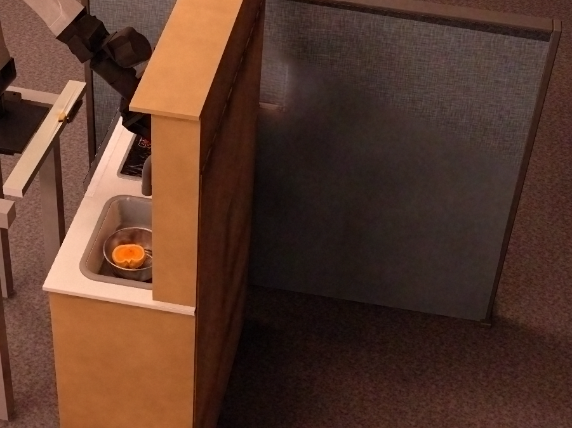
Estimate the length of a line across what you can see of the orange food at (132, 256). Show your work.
Actual span: about 6.2 cm
Opposite edges: (112, 256), (145, 256)
Apparent span = 145 - 112 = 33 px
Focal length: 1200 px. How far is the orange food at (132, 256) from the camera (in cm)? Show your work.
Distance = focal length * actual span / apparent span = 1200 * 6.2 / 33 = 225.5 cm
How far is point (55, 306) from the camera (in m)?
2.204
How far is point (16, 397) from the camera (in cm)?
277.9
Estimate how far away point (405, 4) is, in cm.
252.5
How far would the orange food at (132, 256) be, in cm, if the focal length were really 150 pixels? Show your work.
Distance = focal length * actual span / apparent span = 150 * 6.2 / 33 = 28.2 cm
